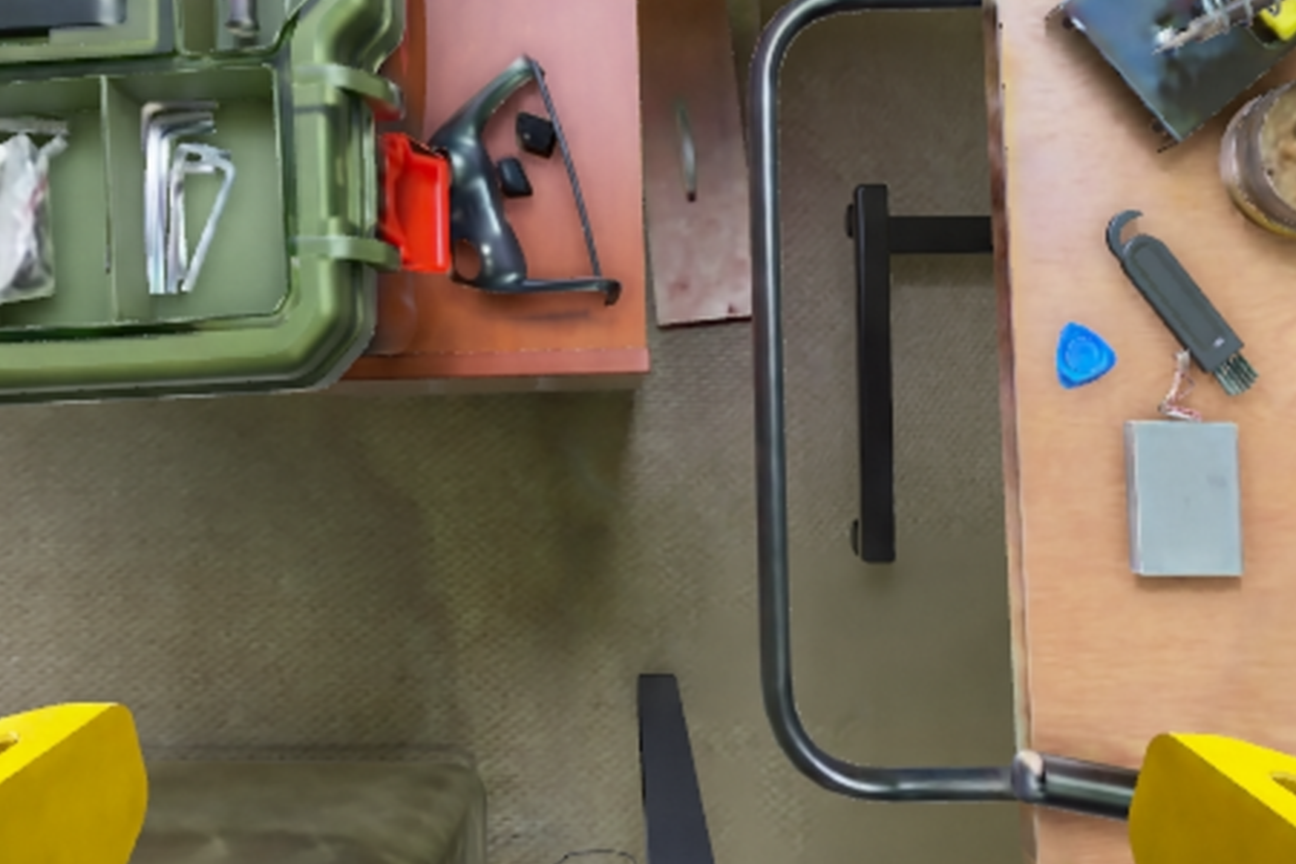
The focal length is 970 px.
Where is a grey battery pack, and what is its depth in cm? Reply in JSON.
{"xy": [1188, 519], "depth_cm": 37.9}
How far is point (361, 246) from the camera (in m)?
0.35
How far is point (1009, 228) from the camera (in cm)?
39.7
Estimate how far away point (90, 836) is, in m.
0.09
